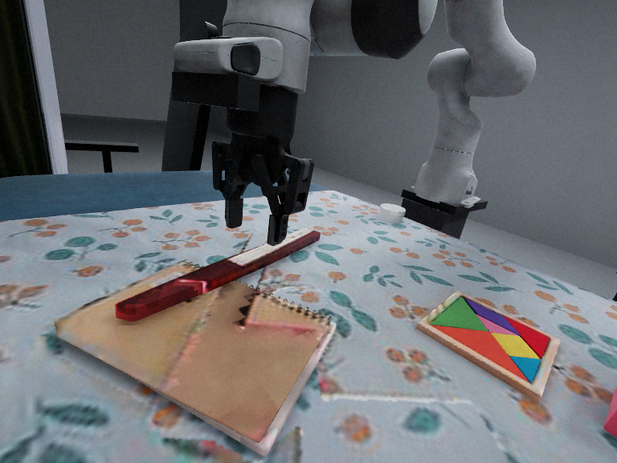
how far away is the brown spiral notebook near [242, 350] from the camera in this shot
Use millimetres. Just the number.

266

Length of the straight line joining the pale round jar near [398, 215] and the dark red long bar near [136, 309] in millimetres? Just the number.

537

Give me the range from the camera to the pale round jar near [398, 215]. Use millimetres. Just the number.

667

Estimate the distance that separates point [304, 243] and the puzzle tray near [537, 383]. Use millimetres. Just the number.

322

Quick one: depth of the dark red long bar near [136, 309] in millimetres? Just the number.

270

